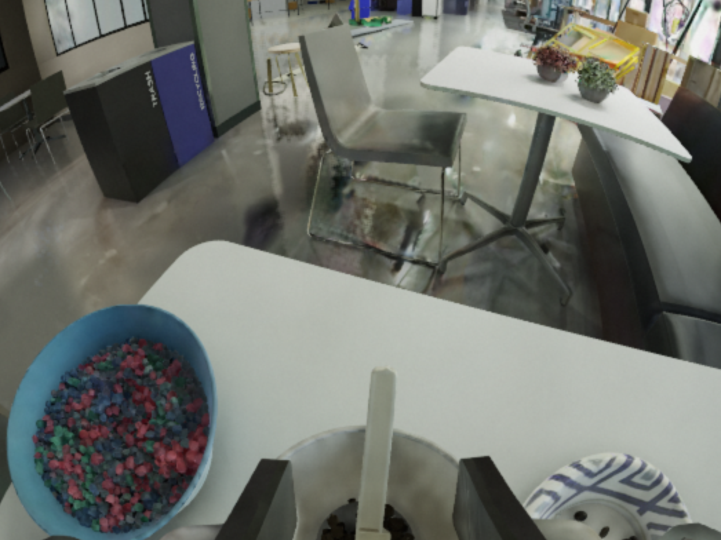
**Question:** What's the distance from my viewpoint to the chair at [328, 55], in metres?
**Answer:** 1.163 m.

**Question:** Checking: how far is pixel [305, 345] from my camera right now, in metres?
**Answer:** 0.286 m.

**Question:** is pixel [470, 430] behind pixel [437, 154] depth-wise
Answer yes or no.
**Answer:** No.

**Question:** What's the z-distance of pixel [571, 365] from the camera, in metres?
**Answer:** 0.262 m.

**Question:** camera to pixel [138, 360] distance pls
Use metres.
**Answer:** 0.221 m.

